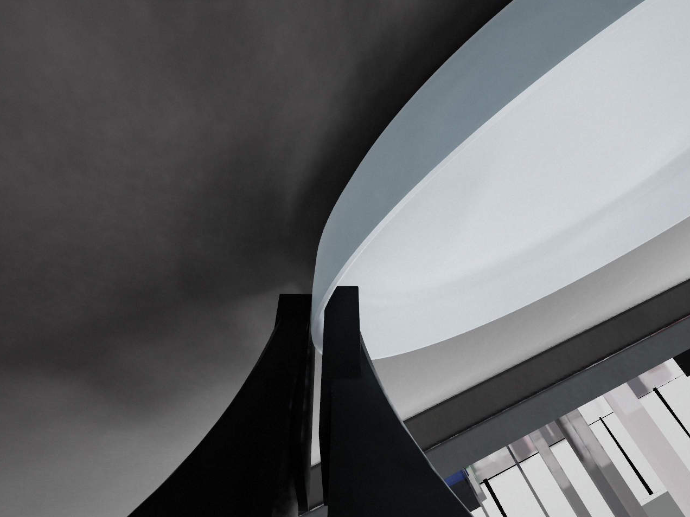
<question>Does the surface at [66, 347] lie farther from the camera than the surface at [528, 37]? Return a boolean.</question>
<answer>True</answer>
<question>Which would the camera see as farther away: the surface at [674, 250] or the surface at [492, 300]?</question>
<answer>The surface at [674, 250].</answer>
<question>Which of the surface at [523, 268] or the surface at [278, 255] is the shorter distance from the camera?</question>
<answer>The surface at [278, 255].</answer>
<question>Between the surface at [523, 268] and the surface at [19, 70], what's the distance? Round it.</question>
<answer>8 inches.</answer>
<question>In this image, is the surface at [19, 70] over 1.1 inches away from the camera? Return a boolean.</question>
<answer>True</answer>
<question>Please estimate how far the surface at [674, 250] lies from the surface at [278, 255]. Round it.</question>
<answer>17 inches.</answer>
<question>Distance between the surface at [528, 37] and the surface at [66, 347] please
Round it.</question>
<answer>5 inches.</answer>
